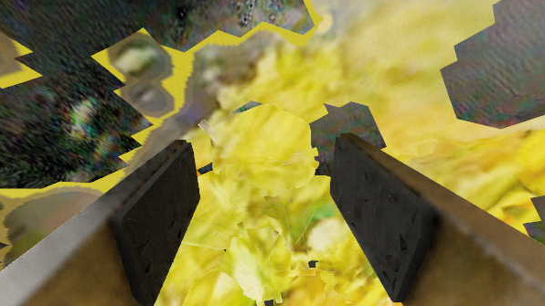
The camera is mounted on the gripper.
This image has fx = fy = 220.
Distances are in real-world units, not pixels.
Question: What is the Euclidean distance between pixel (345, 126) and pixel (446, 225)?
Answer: 3.2 inches.

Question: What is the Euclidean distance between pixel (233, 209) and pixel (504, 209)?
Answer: 4.8 inches.

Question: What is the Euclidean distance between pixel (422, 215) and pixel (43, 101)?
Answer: 5.0 inches.

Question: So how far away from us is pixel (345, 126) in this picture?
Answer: 4.4 inches.

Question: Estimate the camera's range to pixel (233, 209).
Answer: 4.3 inches.

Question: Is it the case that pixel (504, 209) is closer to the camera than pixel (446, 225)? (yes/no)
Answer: No.

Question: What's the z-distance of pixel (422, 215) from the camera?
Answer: 1.5 inches.

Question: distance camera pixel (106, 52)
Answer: 3.1 inches.

